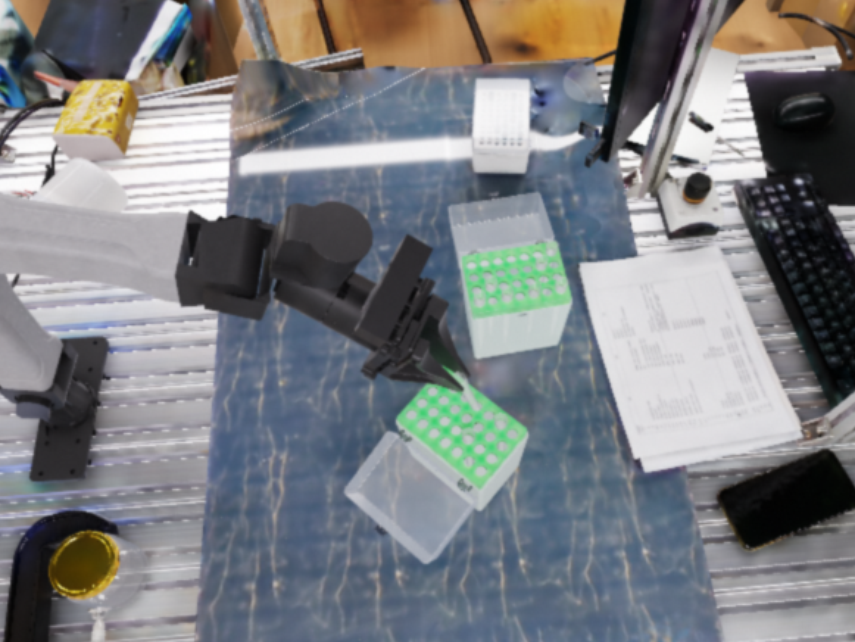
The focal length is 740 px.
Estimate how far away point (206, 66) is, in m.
1.848
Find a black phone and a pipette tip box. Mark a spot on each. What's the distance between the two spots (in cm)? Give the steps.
Black phone: pixel (804, 483), depth ≈ 90.2 cm
Pipette tip box: pixel (509, 234), depth ≈ 99.2 cm
Offset across the image ≈ 47.3 cm
Depth offset = 99.2 - 90.2 = 9.0 cm
Straight-line distance = sqrt(offset across the image^2 + depth offset^2) = sqrt(47.3^2 + 9.0^2) = 48.1 cm
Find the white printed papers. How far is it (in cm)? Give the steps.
Location: (689, 326)
Opposite edges: (659, 251), (722, 456)
Apparent span = sqrt((722 - 659)^2 + (456 - 251)^2) = 214 px
True span ≈ 30.0 cm
Distance = focal length * true span / apparent span = 740 * 30.0 / 214 = 103.7 cm
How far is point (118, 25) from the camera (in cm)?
172.8
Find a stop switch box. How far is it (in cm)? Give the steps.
Location: (695, 218)
Opposite edges: (683, 176), (696, 236)
Apparent span = sqrt((696 - 683)^2 + (236 - 176)^2) = 61 px
True span ≈ 8.8 cm
Distance = focal length * true span / apparent span = 740 * 8.8 / 61 = 106.8 cm
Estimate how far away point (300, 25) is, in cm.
234.1
